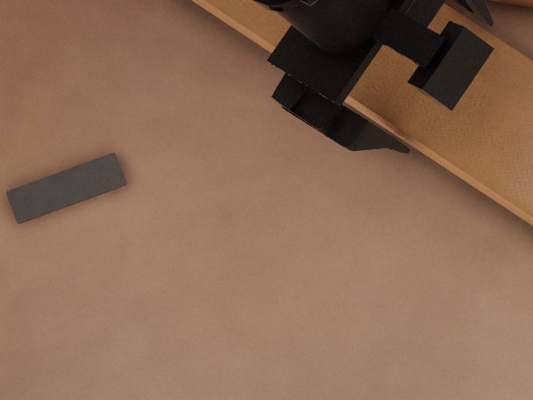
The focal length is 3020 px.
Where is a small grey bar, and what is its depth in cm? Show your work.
Pixel: (44, 191)
Opposite edges: (11, 208), (121, 168)
Size in the image = √((121 − 11)² + (208 − 168)²) = 117 px
True size ≈ 7.0 cm
Depth = focal length × true size ÷ size in the image = 3020 × 7.0 ÷ 117 = 180.7 cm
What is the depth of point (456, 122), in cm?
180.9
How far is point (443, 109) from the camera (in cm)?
181.1
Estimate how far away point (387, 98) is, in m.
1.812
